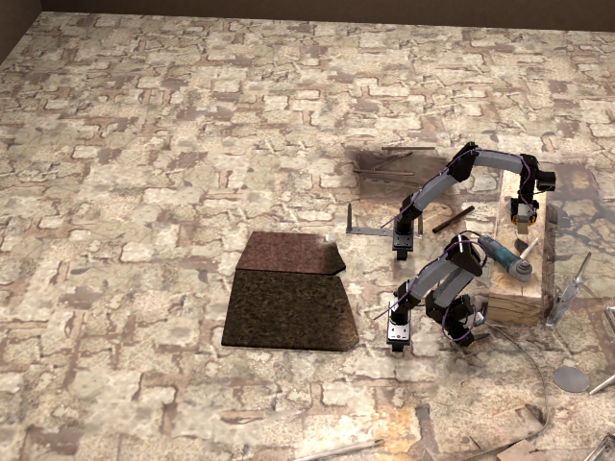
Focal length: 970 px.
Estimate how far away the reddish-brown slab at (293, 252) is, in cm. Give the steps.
Real span ≈ 38.8 cm
Endpoints: (243, 250), (340, 255)
Apparent span = √((340 − 243)² + (255 − 250)²) = 97 px
Distance from the camera = focal length × real span ÷ apparent span = 970 × 38.8 ÷ 97 = 388.0 cm
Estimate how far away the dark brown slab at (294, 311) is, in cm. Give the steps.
Real span ≈ 46.3 cm
Endpoints: (227, 308), (352, 314)
Apparent span = √((352 − 227)² + (314 − 308)²) = 125 px
Distance from the camera = focal length × real span ÷ apparent span = 970 × 46.3 ÷ 125 = 359.3 cm
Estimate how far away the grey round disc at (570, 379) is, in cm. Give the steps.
Real span ≈ 11.7 cm
Endpoints: (554, 379), (589, 379)
Apparent span = 589 − 554 = 35 px
Distance from the camera = focal length × real span ÷ apparent span = 970 × 11.7 ÷ 35 = 324.3 cm
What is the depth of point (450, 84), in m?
5.034
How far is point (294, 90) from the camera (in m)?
4.990
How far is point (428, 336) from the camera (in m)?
3.507
